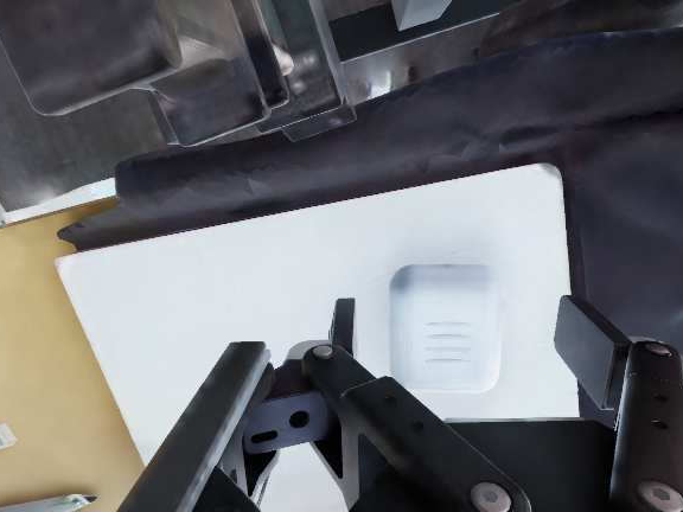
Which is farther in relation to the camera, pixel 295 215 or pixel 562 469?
pixel 295 215

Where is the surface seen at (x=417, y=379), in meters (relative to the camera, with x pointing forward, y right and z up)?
(0.168, 0.029, -0.046)

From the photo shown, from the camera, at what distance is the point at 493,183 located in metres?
0.162

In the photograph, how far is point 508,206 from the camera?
165 millimetres

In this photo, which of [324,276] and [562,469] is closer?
[562,469]

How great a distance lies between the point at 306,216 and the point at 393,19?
0.744 meters

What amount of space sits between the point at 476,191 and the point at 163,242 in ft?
0.402

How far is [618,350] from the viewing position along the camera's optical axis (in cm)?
11.8

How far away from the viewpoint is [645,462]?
0.232ft

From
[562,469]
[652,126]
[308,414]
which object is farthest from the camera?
[652,126]

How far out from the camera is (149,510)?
0.067 metres

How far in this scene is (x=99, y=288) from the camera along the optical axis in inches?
7.55

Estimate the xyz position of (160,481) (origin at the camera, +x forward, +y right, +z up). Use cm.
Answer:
(7.2, -2.8, -3.5)

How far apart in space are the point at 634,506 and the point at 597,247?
12.7 centimetres

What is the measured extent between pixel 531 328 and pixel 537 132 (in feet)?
0.256

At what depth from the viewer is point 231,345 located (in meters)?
0.113

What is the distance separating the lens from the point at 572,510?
2.76 inches
